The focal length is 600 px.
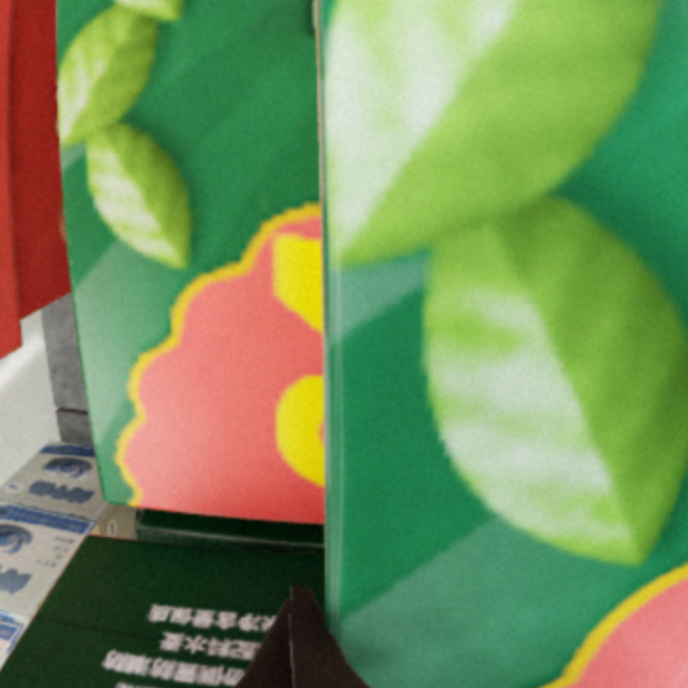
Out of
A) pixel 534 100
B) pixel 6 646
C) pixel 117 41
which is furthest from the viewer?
pixel 6 646

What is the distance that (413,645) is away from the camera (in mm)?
83

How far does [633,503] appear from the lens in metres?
0.073

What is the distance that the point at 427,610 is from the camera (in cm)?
8.0

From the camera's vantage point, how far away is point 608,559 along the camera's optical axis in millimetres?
76

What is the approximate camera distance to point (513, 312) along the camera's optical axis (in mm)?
64

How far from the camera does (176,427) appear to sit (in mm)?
218

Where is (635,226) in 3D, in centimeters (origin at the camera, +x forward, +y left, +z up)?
(6.1, -3.2, 1.2)

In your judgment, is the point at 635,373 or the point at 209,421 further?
the point at 209,421

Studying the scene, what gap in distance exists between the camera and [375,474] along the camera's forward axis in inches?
2.83

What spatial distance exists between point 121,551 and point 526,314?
0.710 feet

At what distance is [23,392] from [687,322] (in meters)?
1.742

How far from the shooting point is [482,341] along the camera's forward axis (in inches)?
2.58

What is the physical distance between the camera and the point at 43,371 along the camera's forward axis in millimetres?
1495

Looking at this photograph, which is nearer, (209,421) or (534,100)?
(534,100)

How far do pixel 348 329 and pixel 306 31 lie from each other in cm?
13.9

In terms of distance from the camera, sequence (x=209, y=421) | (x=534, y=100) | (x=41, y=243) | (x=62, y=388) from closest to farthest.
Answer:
(x=534, y=100) → (x=209, y=421) → (x=41, y=243) → (x=62, y=388)

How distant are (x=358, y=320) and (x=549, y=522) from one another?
0.038 metres

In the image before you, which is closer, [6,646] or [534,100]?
[534,100]

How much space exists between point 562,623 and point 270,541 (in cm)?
17.1

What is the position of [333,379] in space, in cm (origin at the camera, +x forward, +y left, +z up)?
(6.8, 0.1, -0.4)

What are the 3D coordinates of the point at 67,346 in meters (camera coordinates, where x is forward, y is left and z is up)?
(1.308, 0.644, -0.014)

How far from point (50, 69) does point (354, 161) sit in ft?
1.194
